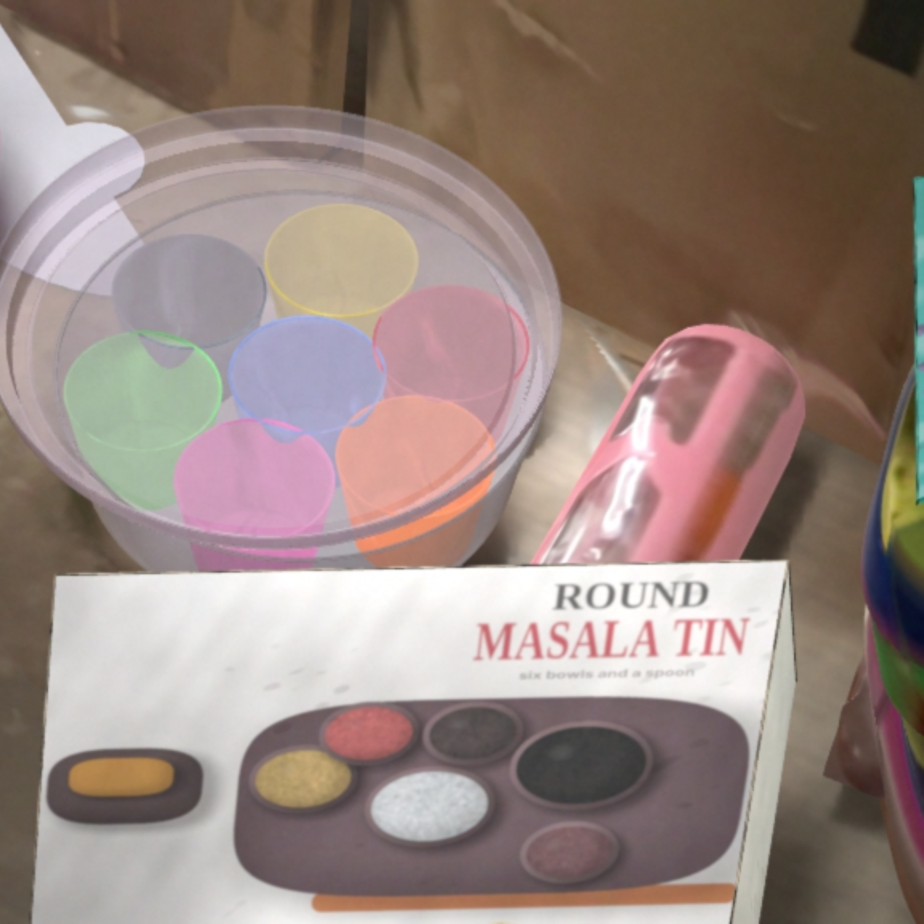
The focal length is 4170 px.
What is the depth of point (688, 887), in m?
1.578
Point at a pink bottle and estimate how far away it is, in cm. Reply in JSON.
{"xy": [674, 453], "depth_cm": 181.6}
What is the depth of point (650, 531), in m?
1.788
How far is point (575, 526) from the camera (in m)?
1.798
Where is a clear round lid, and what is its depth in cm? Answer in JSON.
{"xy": [156, 443], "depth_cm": 184.7}
